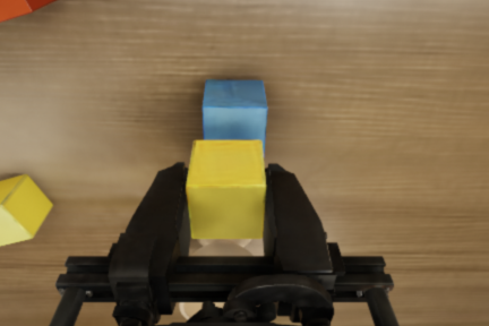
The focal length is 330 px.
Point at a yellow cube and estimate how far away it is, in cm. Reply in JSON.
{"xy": [231, 192], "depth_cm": 12.1}
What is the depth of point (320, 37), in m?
0.164
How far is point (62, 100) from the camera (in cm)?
18.3
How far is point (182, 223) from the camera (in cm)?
11.1
